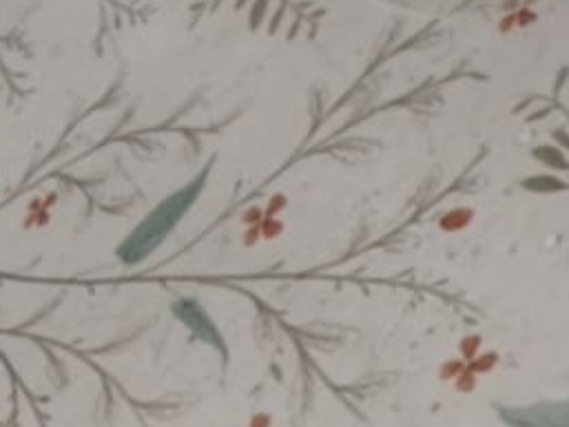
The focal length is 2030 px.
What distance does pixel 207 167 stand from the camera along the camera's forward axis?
1.648 feet

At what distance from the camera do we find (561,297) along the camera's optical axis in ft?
1.324

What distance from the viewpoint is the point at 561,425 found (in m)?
0.385

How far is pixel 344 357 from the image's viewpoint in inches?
17.03

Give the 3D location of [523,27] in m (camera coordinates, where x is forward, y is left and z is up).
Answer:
(0.457, -0.053, 0.041)

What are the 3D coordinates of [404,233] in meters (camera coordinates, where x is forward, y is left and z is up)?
(0.443, -0.026, -0.004)

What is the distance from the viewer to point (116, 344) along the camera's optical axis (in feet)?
1.591

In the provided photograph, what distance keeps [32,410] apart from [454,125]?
4.93 inches

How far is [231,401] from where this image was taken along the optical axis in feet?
1.467

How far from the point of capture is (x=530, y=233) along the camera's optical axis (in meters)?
0.419

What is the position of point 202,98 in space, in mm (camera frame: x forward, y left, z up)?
(521, 21, 29)

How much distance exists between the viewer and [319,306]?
44.7 cm

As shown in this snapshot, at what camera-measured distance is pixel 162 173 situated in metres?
0.513
